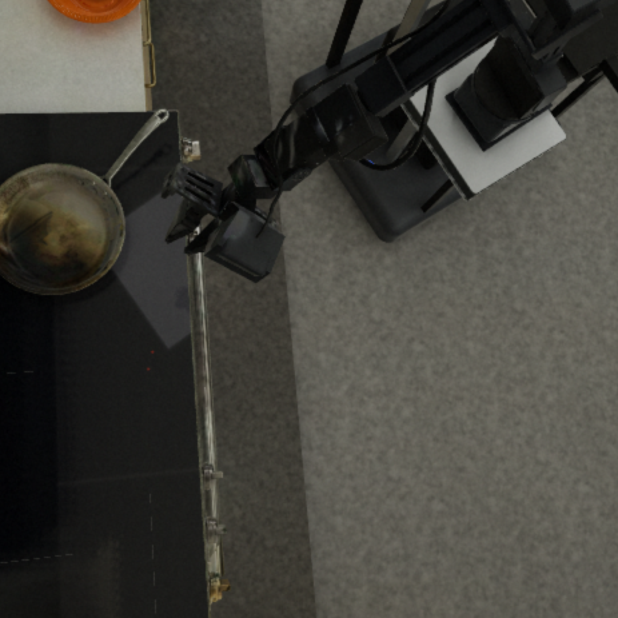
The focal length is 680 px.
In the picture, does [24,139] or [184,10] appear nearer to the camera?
[24,139]

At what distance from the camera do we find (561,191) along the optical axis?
2.202 meters

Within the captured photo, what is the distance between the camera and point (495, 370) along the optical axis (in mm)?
2054

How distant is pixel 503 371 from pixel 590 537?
0.538 meters

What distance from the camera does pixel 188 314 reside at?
1.063m

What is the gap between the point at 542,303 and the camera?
2118mm

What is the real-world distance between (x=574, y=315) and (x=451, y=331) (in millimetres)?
411

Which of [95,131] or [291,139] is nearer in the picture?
[291,139]

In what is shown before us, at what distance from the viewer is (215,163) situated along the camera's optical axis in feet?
6.656

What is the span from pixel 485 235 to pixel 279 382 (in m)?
0.798

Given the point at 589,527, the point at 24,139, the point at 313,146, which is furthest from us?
the point at 589,527

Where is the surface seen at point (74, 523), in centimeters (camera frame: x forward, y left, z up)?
(98.3, 33.7, -30.8)

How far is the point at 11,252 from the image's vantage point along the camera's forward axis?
103.2 cm

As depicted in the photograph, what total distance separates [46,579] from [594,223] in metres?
1.910

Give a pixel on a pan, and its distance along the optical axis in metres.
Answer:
(55,239), 1.048 metres

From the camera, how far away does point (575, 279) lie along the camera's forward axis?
84.73 inches

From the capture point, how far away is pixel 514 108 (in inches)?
35.68

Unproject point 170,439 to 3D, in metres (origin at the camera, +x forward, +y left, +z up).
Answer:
(1.025, 0.208, -0.196)
